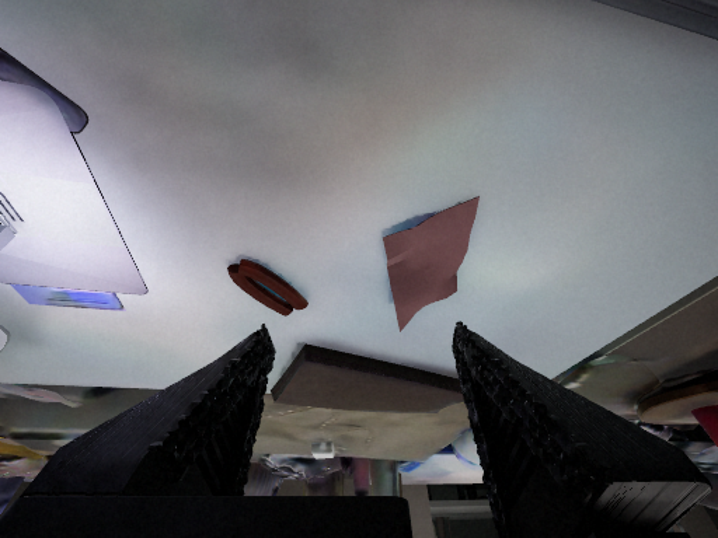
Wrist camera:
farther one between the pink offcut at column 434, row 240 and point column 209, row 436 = pink offcut at column 434, row 240
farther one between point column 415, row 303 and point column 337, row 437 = point column 337, row 437
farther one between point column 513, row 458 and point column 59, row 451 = point column 513, row 458
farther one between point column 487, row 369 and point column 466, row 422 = point column 466, row 422
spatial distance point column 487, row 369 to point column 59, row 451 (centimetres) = 11.0
